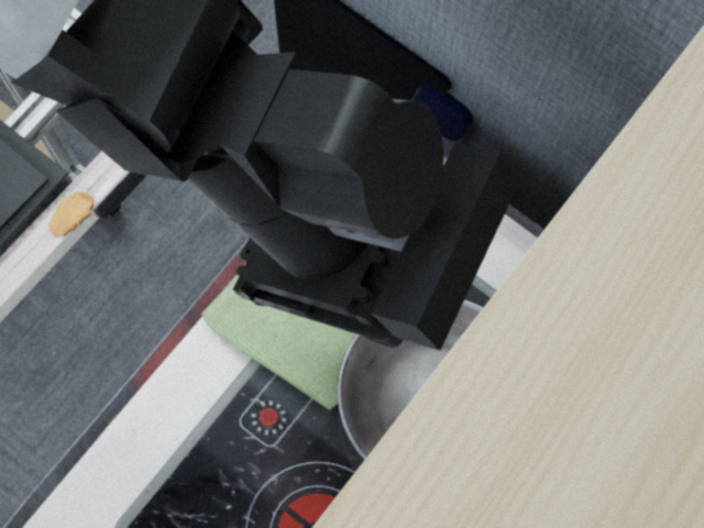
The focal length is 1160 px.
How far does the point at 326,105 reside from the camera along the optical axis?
456 millimetres

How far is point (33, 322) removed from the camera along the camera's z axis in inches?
55.99

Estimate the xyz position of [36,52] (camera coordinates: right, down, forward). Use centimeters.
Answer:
(-11.7, -7.9, 43.2)

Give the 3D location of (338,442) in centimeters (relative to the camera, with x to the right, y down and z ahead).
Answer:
(-0.9, 11.4, 74.1)

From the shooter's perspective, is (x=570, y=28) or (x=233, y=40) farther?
(x=570, y=28)

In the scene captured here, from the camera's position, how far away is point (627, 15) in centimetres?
65.8

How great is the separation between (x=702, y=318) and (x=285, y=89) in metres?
0.210

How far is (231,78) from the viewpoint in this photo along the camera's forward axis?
48.8 centimetres

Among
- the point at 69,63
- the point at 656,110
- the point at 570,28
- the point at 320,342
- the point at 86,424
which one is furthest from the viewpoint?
the point at 86,424

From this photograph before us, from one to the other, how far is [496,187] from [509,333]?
21.1 centimetres

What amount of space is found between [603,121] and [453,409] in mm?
497

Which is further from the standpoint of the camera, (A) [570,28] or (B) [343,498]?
(A) [570,28]

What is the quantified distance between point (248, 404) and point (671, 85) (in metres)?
0.456

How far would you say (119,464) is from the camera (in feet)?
2.427

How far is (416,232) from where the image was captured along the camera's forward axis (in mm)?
523

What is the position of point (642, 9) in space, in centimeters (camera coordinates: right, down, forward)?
(16.0, -14.0, 64.3)

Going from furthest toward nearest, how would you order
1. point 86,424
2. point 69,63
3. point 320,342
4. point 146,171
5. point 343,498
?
1. point 86,424
2. point 320,342
3. point 146,171
4. point 69,63
5. point 343,498

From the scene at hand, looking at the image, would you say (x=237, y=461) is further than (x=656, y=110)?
Yes

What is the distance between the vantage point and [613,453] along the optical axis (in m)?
0.314

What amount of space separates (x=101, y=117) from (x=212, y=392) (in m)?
0.327

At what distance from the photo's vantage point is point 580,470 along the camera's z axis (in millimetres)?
313

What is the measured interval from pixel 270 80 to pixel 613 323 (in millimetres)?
207

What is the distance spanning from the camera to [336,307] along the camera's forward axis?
56.8 centimetres
